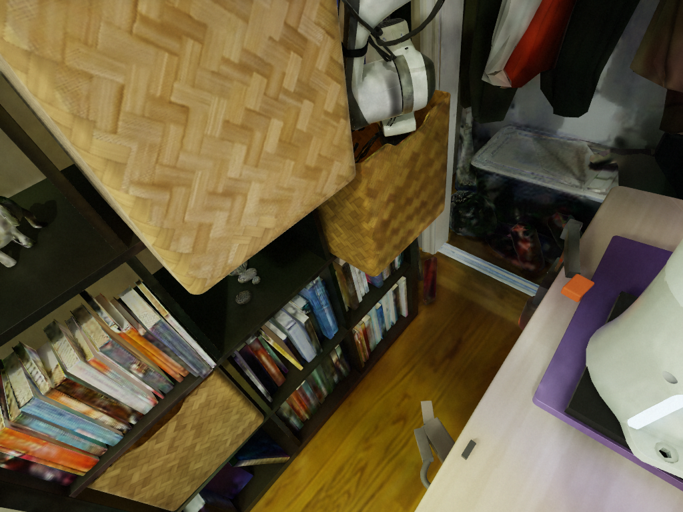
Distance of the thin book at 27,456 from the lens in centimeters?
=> 57.5 centimetres
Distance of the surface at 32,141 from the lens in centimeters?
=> 40.7 centimetres
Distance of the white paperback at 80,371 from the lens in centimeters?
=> 59.0 centimetres
